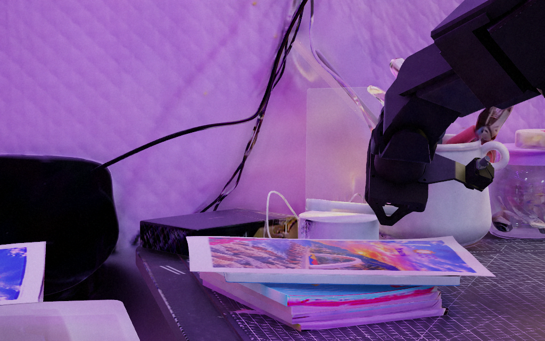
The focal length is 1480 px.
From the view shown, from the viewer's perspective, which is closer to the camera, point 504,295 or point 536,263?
point 504,295

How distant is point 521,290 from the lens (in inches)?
61.81

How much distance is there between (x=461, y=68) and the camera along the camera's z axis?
140.3cm

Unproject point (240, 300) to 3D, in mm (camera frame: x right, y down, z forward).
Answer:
(-32, 131, 1492)

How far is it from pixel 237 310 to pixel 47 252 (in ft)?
1.438

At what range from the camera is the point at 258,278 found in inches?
55.77

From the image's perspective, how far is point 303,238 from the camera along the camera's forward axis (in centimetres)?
174.6

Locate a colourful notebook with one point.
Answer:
[388, 299]

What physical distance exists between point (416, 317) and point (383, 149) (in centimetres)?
24.0

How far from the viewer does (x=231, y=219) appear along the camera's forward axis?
1.777 m

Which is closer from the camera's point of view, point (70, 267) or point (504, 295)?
point (504, 295)

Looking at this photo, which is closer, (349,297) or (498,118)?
(349,297)

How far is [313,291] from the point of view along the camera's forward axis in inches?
55.69

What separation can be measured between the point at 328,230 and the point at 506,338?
394 millimetres

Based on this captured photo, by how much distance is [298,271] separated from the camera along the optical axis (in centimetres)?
142.6

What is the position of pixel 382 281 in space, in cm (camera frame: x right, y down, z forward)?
(10.6, 10.7, 142.6)

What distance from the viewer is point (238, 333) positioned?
4.502 ft

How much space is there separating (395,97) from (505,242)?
349 millimetres

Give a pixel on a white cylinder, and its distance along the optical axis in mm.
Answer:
(351, 207), 1724 mm
